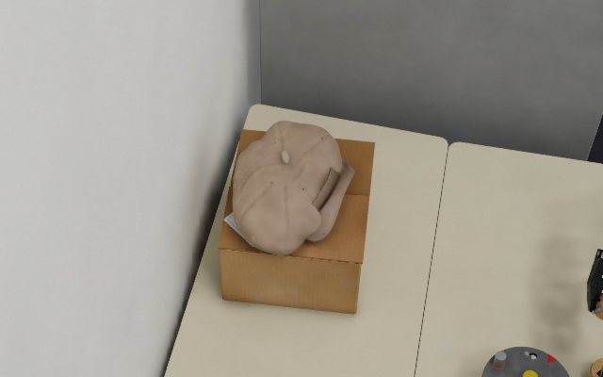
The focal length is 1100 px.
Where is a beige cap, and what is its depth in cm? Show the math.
Location: (279, 204)
Endpoints: (235, 166), (339, 208)
Apparent size = √((339 - 235)² + (208 - 166)²) = 112 px
True size ≈ 17.6 cm
Depth = focal length · true size / apparent size = 1100 · 17.6 / 112 = 172.9 cm
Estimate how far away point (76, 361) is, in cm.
129.3
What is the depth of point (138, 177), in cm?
145.5
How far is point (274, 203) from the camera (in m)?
1.677
